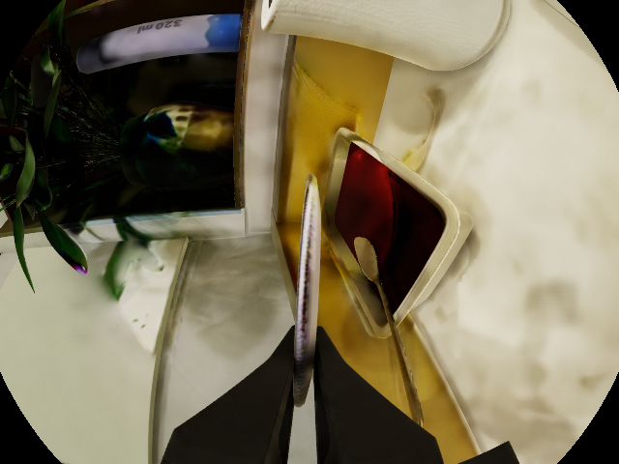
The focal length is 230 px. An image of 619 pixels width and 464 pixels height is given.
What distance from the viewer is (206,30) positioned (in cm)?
18.4

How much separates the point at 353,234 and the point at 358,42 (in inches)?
7.66

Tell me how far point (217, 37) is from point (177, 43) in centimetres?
5.0

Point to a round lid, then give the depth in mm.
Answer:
(307, 302), 69 mm

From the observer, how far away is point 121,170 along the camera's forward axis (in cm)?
38.6

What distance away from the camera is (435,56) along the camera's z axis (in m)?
0.126

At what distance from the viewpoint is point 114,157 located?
0.247 m

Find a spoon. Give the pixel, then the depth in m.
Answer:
(368, 256), 0.229 m

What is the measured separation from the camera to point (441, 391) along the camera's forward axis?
0.536ft

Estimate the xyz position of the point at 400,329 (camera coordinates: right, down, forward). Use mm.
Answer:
(96, 102, 219)

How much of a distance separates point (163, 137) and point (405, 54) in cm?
28.3

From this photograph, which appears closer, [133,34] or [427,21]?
[427,21]

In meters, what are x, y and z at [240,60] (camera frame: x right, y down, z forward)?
(-0.078, -0.193, 0.205)

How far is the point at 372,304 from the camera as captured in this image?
8.41 inches

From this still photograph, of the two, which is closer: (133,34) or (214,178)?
(133,34)

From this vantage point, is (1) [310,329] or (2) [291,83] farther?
(2) [291,83]

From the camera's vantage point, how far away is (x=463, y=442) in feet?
0.385

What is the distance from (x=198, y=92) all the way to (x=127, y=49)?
194 mm

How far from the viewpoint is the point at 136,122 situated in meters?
0.239
